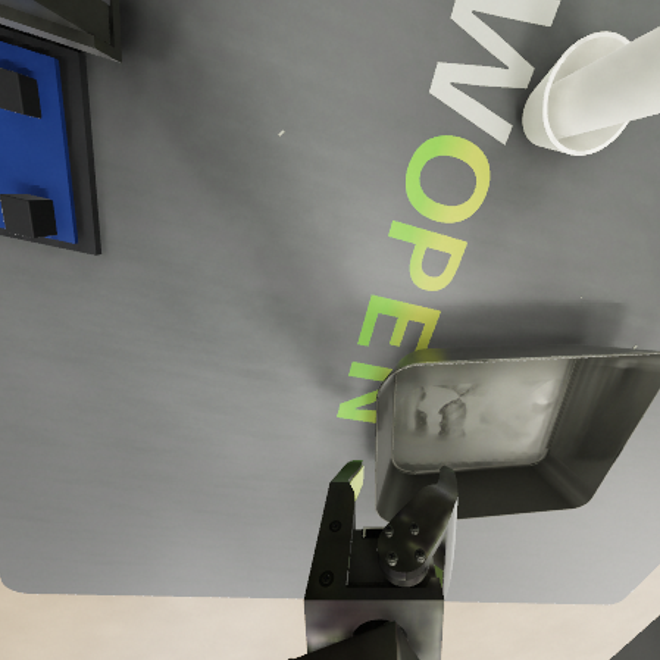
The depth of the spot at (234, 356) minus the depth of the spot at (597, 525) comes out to -5.3 cm.
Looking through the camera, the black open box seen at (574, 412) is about 16.0 cm away.
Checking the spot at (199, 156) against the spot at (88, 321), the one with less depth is the spot at (199, 156).
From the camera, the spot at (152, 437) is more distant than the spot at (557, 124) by 11.2 cm.
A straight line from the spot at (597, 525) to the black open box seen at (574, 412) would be 15.4 cm long.
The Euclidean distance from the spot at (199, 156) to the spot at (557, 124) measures 14.3 cm.
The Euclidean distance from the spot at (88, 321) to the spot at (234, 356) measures 6.8 cm.
